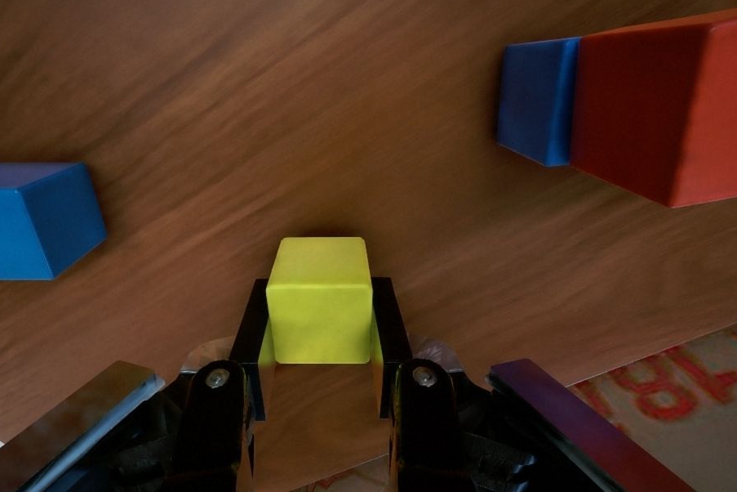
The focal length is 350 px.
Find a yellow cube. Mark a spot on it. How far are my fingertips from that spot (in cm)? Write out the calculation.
Where the fingertips would meet: at (323, 300), depth ≈ 12.0 cm
Yellow cube: at (317, 273), depth ≈ 9.7 cm
Forward = object depth - fingertip depth = 9.7 - 12.0 = -2.3 cm
Right of the fingertips ≈ -0.1 cm
Down from the fingertips ≈ -1.2 cm
Distance = sqrt(forward^2 + right^2 + down^2) = sqrt((-2.3)^2 + (-0.1)^2 + (-1.2)^2) = 2.6 cm
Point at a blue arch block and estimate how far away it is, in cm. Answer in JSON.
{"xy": [528, 134], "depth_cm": 9.4}
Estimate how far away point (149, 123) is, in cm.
11.2
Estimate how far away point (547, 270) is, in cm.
13.6
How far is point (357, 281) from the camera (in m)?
0.09
